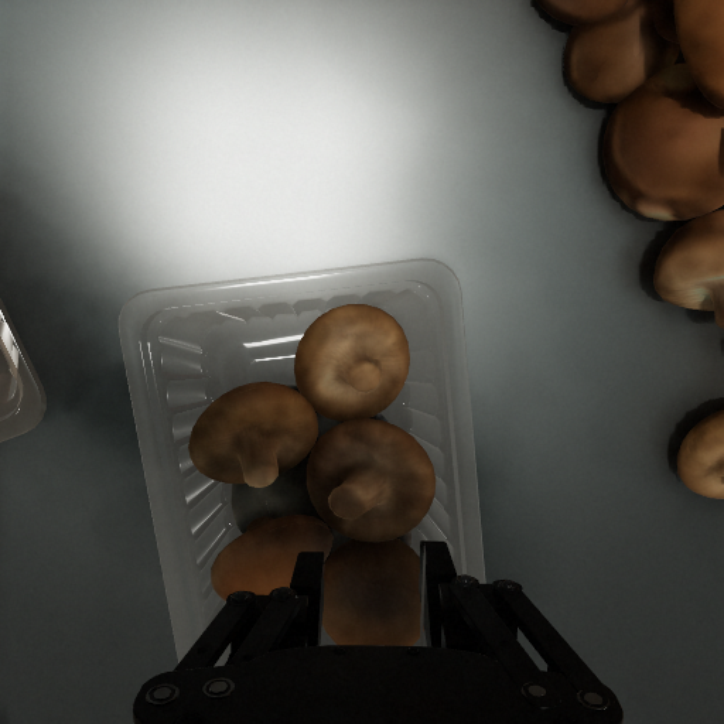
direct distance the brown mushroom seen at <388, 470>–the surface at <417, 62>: 15.4 centimetres
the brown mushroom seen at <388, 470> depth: 27.9 centimetres
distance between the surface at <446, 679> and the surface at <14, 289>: 22.8 centimetres
